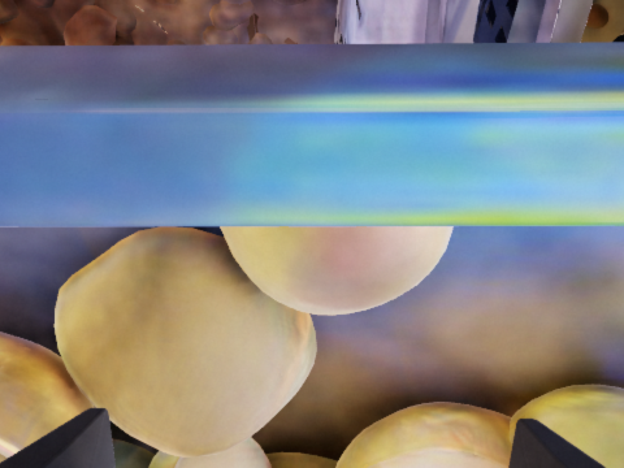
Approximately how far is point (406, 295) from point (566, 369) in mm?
59

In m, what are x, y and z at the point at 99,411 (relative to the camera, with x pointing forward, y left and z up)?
(0.107, 0.033, -0.028)

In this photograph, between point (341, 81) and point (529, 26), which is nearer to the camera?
point (341, 81)

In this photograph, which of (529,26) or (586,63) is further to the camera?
(529,26)

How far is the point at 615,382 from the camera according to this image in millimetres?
205

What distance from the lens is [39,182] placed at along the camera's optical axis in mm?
95

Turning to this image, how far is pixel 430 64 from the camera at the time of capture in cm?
9.4

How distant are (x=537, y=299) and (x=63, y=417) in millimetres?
123

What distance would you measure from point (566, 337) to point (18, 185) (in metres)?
0.152

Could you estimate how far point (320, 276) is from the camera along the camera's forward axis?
5.49 inches

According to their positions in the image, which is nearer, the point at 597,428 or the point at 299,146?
the point at 299,146

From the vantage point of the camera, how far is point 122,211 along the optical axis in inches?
3.85

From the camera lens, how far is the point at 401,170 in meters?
0.092

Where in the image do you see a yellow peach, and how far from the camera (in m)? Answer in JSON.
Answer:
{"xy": [221, 376], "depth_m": 0.158}

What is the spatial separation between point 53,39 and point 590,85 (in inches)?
16.56

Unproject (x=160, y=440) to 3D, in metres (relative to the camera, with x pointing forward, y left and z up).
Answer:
(0.160, 0.035, -0.048)

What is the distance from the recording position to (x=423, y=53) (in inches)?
3.78

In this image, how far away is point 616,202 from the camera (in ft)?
0.312
